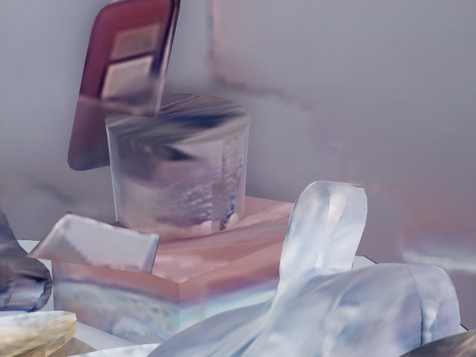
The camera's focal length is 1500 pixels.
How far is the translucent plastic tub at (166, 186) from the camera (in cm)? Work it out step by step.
Real span: about 11.7 cm
Edge pixels: (76, 105), (250, 118)
Span in pixels = sqrt((250 - 76)^2 + (118 - 105)^2) = 174 px
Distance from the camera = focal length * real span / span in pixels = 1500 * 11.7 / 174 = 100.9 cm
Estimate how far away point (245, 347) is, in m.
0.77
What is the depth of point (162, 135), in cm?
95.5
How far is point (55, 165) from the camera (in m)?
1.07
